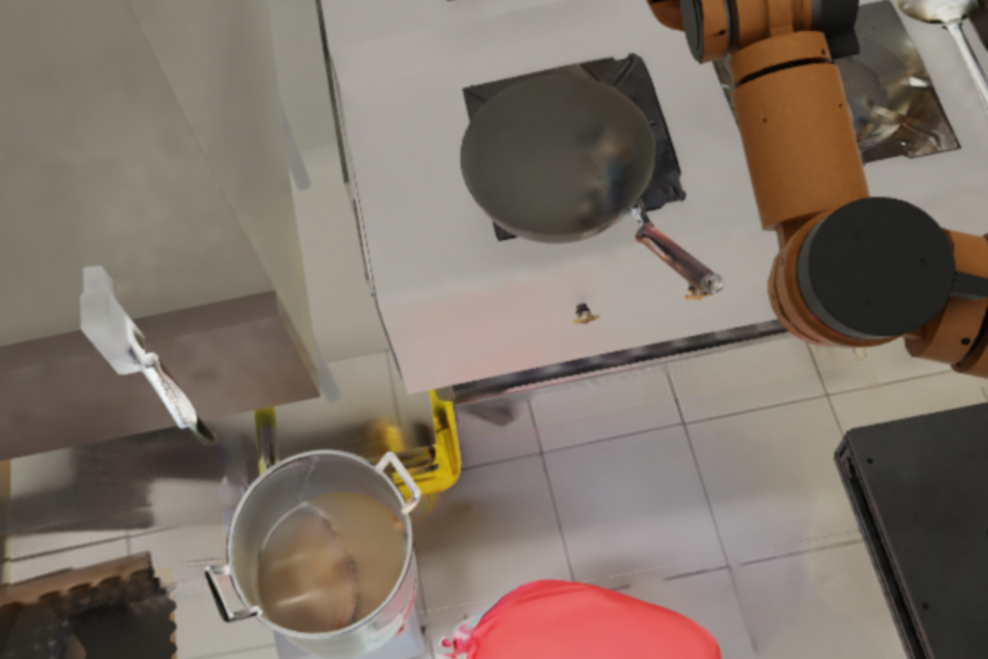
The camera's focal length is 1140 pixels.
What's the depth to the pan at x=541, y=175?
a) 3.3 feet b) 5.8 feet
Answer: b)
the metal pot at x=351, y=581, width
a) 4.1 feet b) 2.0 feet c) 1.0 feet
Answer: c)
